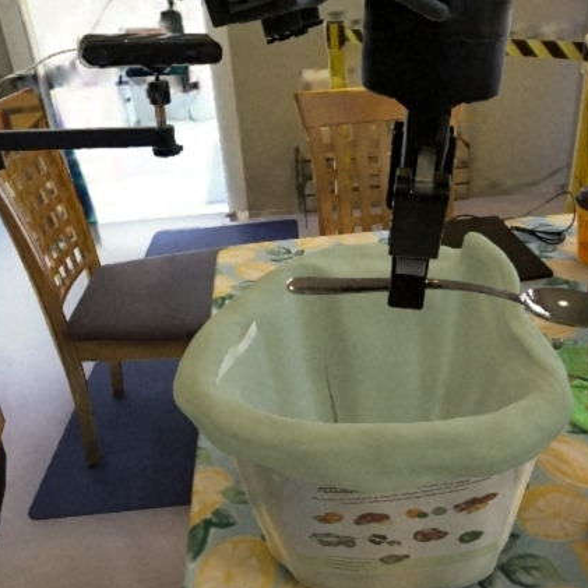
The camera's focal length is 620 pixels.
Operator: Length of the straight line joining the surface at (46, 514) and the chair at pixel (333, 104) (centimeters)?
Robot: Approx. 125 cm
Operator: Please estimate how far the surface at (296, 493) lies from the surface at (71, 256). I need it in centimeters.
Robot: Approx. 139 cm
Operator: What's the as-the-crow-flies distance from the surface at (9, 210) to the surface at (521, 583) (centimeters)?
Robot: Approx. 125 cm
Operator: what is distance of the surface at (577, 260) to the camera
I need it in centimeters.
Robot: Approx. 104 cm
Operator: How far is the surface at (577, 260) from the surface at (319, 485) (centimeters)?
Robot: Approx. 78 cm
